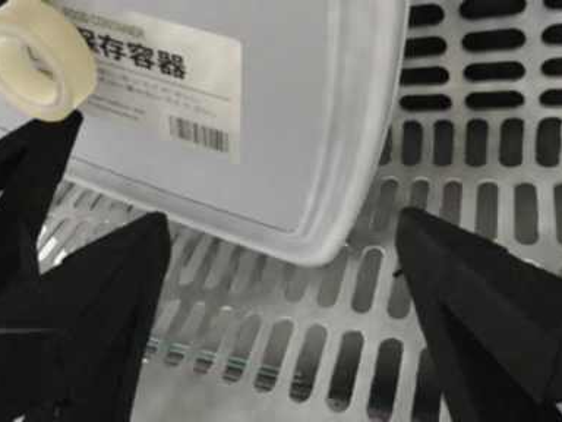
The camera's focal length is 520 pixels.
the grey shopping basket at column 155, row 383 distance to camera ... 22.6 centimeters
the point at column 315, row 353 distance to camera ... 48.1 centimeters
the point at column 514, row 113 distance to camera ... 23.4 centimeters
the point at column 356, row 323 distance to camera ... 21.4 centimeters
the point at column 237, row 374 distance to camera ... 54.2 centimeters
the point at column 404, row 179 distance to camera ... 25.4 centimeters
